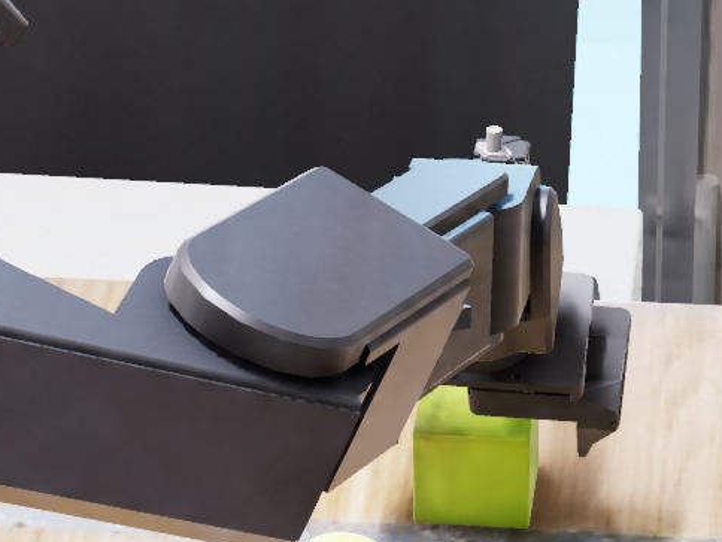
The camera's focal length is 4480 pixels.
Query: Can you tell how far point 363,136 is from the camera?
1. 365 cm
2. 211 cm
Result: 1
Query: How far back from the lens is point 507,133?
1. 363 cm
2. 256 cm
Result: 1
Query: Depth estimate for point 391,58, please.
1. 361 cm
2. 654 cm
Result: 1
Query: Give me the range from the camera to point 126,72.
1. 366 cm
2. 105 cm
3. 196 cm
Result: 1
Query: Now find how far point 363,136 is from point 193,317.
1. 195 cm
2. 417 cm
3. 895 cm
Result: 1
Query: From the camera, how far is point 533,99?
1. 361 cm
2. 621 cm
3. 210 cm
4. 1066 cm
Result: 1
